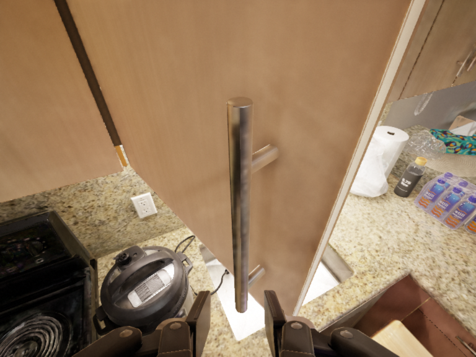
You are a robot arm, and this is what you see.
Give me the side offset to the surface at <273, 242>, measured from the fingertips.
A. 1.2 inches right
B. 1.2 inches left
A.

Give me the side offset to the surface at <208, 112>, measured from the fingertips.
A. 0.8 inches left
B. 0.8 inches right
A.

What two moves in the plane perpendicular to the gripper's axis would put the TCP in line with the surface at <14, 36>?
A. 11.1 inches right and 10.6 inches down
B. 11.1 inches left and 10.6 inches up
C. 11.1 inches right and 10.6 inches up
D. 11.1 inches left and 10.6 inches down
B.

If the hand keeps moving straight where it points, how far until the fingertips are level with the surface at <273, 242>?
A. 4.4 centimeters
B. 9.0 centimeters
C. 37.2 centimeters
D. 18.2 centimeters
A.

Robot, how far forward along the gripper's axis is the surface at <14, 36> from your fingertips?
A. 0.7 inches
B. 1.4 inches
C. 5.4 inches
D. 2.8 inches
C.

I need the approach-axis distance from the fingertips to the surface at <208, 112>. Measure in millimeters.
21 millimeters.

